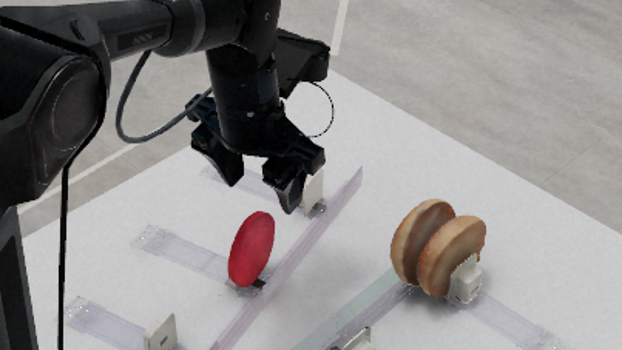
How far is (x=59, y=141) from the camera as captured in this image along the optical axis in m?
0.578

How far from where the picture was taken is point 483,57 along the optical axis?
273.8cm

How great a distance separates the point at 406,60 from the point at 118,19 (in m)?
2.125

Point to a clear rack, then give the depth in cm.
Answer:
(114,332), 100.1 cm

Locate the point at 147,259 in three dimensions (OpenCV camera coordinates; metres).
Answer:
(-0.178, 0.092, 1.086)

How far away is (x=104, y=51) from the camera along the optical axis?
1.976 feet

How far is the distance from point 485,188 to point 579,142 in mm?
1356

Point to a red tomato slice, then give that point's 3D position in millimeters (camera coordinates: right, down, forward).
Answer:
(252, 239), at (-60, 66, 1018)

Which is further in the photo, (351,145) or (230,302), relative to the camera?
(351,145)

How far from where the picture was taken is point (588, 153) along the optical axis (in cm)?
242.9

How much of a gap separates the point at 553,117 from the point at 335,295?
1615 mm

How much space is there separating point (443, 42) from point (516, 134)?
435 mm

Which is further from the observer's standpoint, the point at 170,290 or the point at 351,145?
the point at 351,145

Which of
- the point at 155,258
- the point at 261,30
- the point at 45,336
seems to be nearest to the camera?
the point at 261,30

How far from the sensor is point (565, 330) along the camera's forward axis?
1019 mm

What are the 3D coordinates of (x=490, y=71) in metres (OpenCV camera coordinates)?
(0.474, -0.275, 2.688)

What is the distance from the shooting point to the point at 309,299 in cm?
104.5

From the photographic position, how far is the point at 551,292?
1059 millimetres

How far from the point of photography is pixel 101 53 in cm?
60.0
